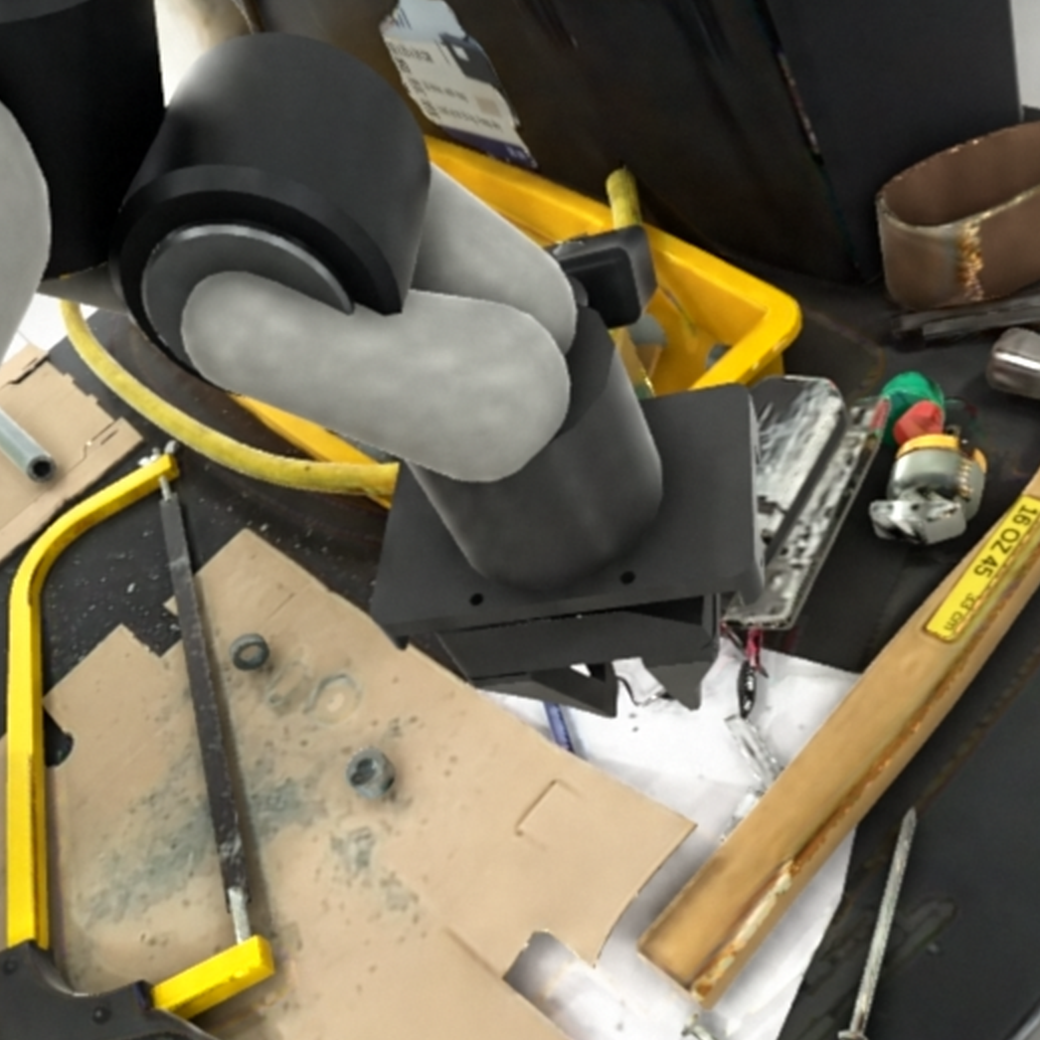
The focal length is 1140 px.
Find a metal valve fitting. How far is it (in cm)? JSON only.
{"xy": [916, 511], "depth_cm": 45.5}
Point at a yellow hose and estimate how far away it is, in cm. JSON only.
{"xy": [192, 429], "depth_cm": 61.9}
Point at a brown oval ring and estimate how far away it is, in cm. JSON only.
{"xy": [1024, 208], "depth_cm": 50.2}
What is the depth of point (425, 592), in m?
0.301
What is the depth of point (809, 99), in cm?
48.8
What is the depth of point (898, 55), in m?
0.509
